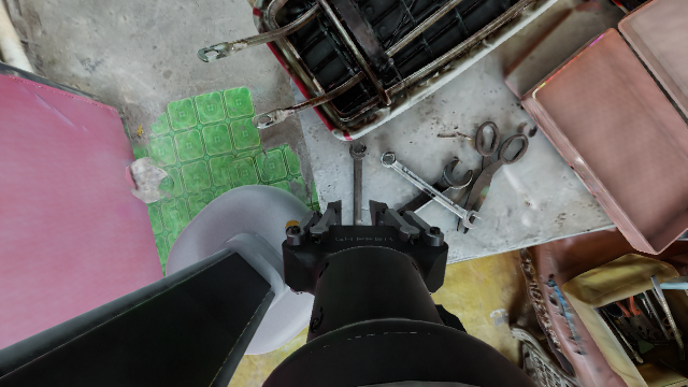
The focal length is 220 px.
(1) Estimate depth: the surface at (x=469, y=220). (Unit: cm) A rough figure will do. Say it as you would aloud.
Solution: Twenty-seven centimetres.
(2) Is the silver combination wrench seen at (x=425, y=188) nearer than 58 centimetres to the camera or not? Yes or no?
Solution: Yes.
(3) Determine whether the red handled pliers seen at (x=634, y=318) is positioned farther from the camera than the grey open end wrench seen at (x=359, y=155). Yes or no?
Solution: Yes.
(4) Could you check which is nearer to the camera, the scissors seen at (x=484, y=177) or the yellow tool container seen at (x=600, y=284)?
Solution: The scissors.
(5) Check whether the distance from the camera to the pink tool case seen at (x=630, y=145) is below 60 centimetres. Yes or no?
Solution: Yes.
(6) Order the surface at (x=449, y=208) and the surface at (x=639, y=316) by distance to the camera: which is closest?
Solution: The surface at (x=449, y=208).
